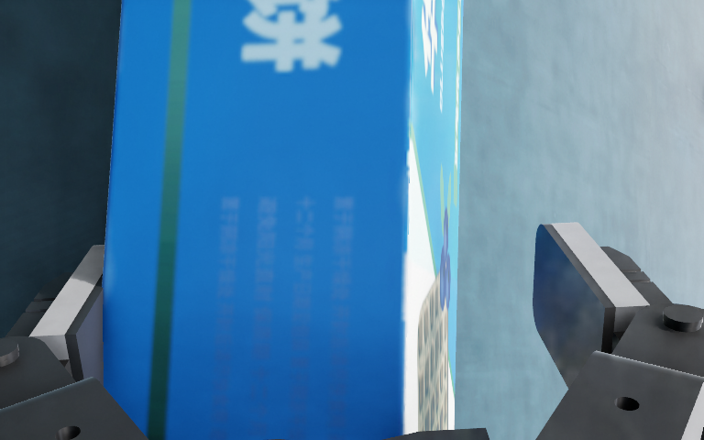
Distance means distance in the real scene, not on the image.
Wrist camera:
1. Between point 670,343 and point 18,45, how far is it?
Roughly 0.138 m
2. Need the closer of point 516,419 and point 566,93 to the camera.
Point 516,419
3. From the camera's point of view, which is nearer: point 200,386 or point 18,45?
Point 200,386
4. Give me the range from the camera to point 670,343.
Roughly 0.102 m
